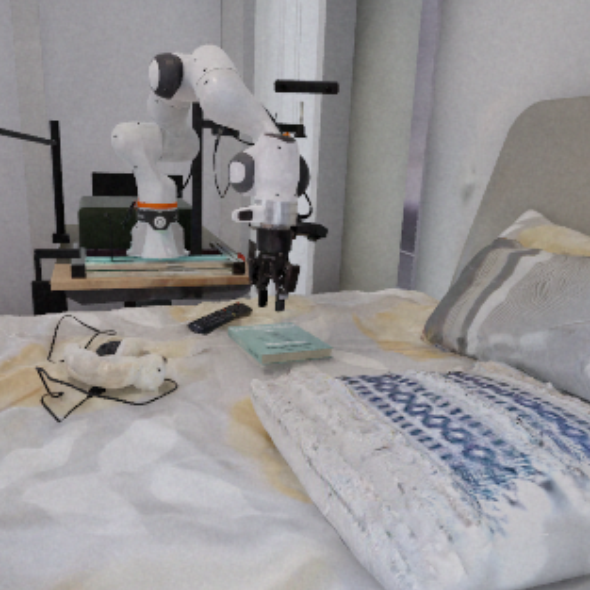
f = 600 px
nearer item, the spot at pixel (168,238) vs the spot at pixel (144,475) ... The spot at pixel (144,475).
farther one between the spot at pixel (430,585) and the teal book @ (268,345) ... The teal book @ (268,345).
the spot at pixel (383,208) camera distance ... 118.9 in.
